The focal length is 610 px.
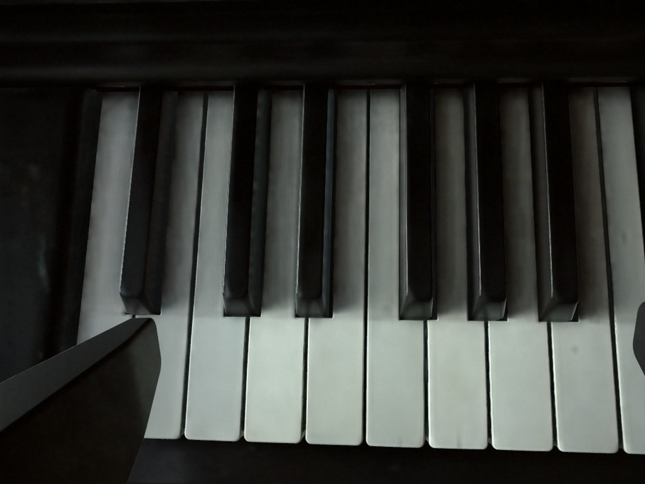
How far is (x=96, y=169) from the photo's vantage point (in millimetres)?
263

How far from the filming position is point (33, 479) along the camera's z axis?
72 mm

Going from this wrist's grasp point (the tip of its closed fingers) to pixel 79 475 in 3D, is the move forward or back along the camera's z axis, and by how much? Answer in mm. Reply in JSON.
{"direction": "back", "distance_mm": 30}

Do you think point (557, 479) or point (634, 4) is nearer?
point (634, 4)

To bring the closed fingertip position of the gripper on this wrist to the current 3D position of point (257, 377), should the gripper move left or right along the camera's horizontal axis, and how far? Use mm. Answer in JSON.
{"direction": "left", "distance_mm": 39}

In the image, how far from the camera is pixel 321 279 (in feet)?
0.766

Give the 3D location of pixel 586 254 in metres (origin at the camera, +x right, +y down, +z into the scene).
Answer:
(0.104, 0.005, 0.240)

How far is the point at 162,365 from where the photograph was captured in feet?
0.797

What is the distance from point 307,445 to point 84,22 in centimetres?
18.8

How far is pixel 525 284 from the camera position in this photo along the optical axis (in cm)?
24.0

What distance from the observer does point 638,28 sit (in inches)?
8.55

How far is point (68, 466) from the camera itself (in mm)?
79

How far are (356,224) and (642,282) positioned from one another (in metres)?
0.113

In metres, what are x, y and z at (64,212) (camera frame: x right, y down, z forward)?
(-0.106, -0.012, 0.249)

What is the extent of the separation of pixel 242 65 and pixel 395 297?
111 mm

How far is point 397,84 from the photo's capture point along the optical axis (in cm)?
25.8

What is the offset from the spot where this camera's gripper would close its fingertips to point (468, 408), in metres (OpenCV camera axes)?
(0.042, 0.046, 0.120)

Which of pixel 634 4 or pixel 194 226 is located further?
pixel 194 226

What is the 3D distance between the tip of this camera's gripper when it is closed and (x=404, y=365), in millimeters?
130

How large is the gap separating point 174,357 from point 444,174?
0.434 ft

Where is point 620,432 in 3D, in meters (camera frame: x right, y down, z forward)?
(0.112, 0.072, 0.229)

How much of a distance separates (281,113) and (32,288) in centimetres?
12.4

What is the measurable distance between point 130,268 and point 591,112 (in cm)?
19.8

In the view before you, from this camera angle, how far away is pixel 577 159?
24.8cm
